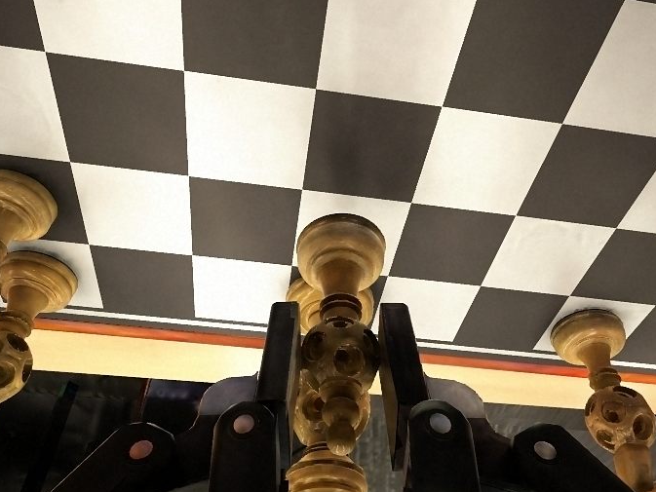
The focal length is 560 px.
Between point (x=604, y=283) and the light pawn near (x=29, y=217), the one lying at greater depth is point (x=604, y=283).
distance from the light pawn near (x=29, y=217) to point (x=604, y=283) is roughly twenty-two centimetres
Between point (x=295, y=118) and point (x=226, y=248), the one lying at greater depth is point (x=226, y=248).
